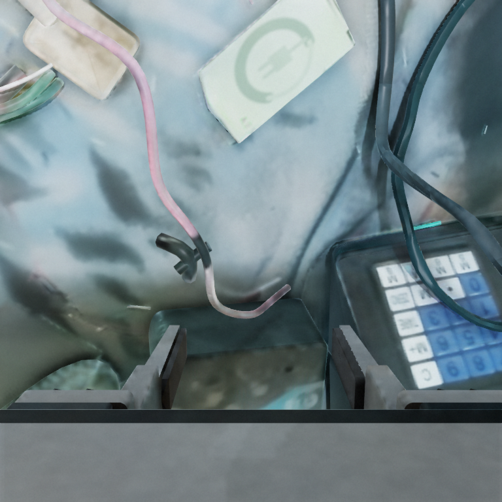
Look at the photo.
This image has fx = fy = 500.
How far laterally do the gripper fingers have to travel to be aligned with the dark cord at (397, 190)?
6.6 cm to the right.

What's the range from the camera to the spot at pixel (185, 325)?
24.2 cm.

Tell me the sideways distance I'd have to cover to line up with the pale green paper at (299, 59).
1.8 cm to the right.

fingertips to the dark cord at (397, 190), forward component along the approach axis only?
5.0 cm.

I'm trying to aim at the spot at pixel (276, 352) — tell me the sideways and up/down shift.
0.9 cm to the right, 1.8 cm down.

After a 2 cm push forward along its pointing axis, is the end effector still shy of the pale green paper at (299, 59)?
Yep.

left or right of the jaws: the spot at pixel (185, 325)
Left.

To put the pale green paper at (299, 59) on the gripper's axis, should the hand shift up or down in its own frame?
Up.

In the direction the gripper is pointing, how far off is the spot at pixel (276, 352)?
3.0 cm.

